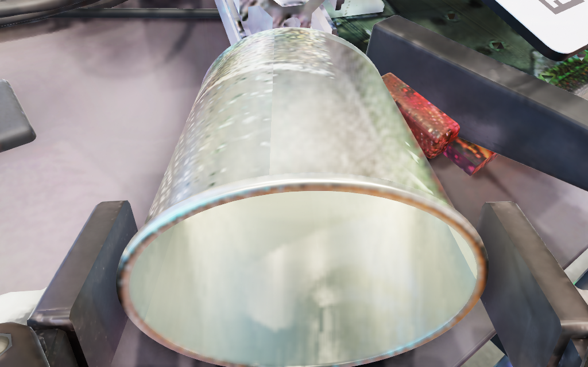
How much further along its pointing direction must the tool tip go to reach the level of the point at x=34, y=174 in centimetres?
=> 2.9 cm.
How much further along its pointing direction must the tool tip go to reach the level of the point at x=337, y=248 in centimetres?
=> 0.7 cm.
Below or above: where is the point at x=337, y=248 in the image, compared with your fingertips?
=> Below.
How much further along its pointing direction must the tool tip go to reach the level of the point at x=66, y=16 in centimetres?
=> 10.7 cm.
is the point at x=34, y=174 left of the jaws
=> Yes.
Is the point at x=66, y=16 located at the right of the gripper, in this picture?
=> No.
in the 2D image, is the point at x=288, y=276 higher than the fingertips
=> No.
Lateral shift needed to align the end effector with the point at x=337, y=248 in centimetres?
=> 0.9 cm right.
